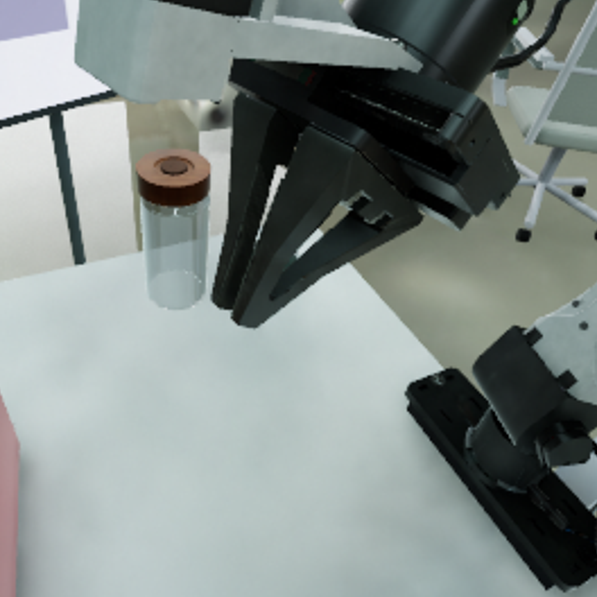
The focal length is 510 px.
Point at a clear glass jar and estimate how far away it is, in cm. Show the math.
Position in the image: (184, 258)
Opposite edges: (143, 251), (207, 251)
Size in pixels = 207 - 143 = 64 px
True size ≈ 7.2 cm
Depth = focal length × true size / size in pixels = 510 × 7.2 / 64 = 57.4 cm
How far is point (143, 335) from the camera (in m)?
0.587
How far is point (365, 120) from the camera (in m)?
0.179
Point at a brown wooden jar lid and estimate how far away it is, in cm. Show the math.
Position in the image: (157, 170)
Opposite edges: (135, 178), (210, 178)
Size in pixels = 210 - 135 = 75 px
True size ≈ 7.6 cm
Depth = focal length × true size / size in pixels = 510 × 7.6 / 75 = 51.7 cm
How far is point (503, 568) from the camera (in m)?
0.421
